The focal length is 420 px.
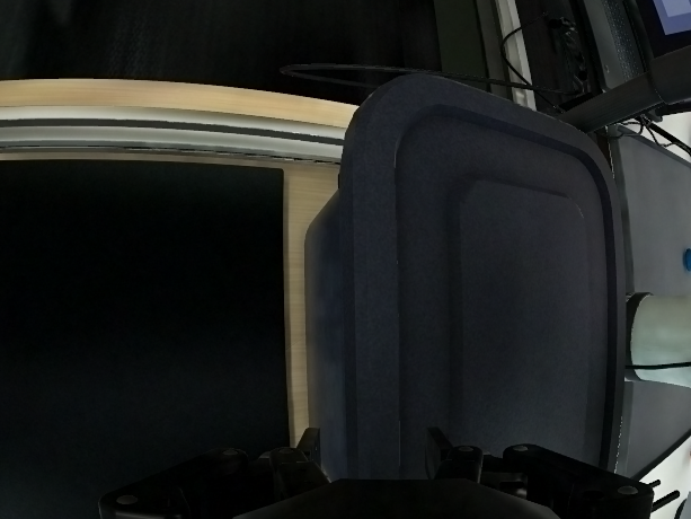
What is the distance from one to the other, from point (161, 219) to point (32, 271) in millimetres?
141

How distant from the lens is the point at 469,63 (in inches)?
38.45

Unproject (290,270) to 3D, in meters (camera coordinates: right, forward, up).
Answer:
(-0.060, 0.452, -0.011)

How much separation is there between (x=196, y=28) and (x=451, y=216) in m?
1.250

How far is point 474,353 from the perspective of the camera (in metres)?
0.252

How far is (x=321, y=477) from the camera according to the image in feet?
0.319

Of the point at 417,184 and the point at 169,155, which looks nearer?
the point at 417,184

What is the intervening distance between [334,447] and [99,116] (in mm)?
372

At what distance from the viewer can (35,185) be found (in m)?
0.329

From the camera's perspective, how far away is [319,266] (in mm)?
374

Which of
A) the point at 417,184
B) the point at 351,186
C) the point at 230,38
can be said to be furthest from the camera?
the point at 230,38

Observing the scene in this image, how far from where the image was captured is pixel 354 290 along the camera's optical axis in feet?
0.735

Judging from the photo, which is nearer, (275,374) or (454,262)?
(454,262)

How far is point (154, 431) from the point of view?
359 mm

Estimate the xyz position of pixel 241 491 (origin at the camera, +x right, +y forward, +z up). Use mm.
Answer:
(-34, 118, -74)

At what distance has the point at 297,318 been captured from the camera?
0.451m

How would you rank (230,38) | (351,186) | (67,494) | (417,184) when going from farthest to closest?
1. (230,38)
2. (67,494)
3. (417,184)
4. (351,186)

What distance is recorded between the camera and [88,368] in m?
0.339

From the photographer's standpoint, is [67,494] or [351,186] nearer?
[351,186]

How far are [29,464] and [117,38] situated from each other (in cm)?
120.2

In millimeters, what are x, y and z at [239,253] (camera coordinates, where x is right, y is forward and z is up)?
(-106, 413, 7)

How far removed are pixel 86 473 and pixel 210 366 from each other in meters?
0.175

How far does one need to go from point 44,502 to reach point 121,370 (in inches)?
6.80
